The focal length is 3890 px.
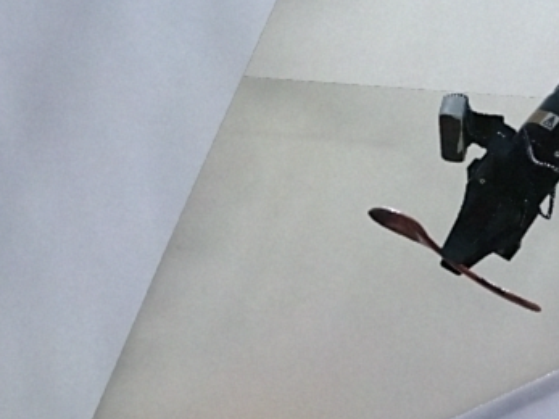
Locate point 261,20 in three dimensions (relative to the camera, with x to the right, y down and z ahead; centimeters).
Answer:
(-2.0, -21.5, 442.8)

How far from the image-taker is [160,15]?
4105 mm

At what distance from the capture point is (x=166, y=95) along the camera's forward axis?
4146 mm

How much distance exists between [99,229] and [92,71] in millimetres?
169

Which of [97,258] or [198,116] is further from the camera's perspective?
[198,116]

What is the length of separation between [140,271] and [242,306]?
0.115 m

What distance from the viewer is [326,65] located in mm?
4370

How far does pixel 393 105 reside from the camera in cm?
430.0

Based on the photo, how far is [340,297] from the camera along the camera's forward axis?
160.78 inches

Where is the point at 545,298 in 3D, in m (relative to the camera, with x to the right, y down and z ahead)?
(0.276, 0.093, 4.033)

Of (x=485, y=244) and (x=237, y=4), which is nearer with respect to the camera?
(x=485, y=244)

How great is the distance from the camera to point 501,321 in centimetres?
401.8

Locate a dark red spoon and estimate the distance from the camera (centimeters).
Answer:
(416, 229), 337.8 centimeters

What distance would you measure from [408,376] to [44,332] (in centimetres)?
38.8

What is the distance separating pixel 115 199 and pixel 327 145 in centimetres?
33.7

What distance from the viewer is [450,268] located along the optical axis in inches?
132.99

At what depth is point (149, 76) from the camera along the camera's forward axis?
13.414 feet
